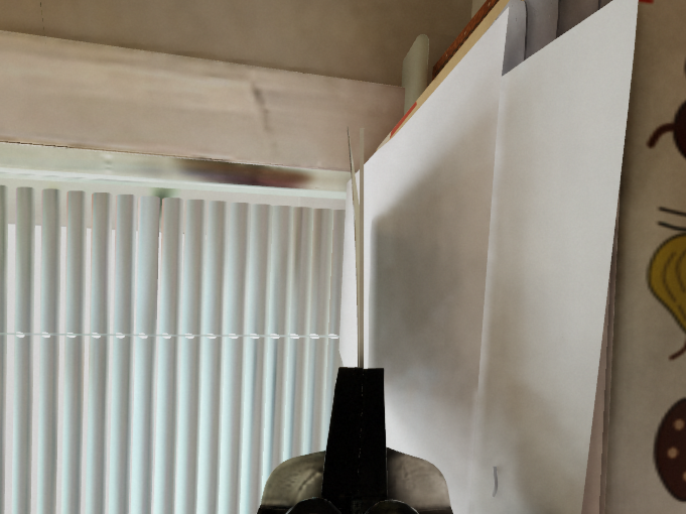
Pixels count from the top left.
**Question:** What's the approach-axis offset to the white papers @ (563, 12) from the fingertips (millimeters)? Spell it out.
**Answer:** thirty-two millimetres

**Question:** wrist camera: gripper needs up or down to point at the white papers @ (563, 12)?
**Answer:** up

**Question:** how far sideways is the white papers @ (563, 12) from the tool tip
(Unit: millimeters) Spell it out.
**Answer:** right: fifty-one millimetres

